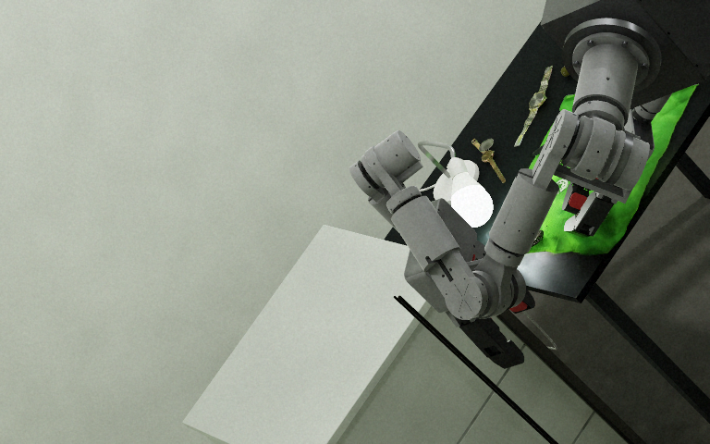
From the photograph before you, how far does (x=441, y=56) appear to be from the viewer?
5.311 m

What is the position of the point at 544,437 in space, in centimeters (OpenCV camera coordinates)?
(37.9, 42.9, 424.9)

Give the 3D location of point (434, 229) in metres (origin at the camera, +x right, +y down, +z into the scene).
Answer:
(0.131, 0.013, 3.534)

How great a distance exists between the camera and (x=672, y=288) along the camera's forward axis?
5.051 metres

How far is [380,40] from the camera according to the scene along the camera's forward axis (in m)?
5.208

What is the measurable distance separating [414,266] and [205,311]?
1474 mm

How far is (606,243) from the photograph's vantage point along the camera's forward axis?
13.754 ft

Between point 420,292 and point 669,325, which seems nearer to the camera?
point 420,292

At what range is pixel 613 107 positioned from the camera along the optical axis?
136.82 inches

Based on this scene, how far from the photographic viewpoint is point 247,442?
14.096 ft

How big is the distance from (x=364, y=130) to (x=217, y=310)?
0.578 m

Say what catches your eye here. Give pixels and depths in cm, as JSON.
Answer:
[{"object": "white lamp", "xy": [474, 200], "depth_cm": 439.2}]

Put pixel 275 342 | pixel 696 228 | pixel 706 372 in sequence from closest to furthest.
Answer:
pixel 275 342 → pixel 706 372 → pixel 696 228

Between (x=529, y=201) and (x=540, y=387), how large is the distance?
1.003m

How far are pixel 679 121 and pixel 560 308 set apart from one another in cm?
108.9

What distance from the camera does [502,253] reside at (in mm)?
3516

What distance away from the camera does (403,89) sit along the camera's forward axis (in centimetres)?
526.3

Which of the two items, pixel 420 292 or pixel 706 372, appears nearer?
pixel 420 292
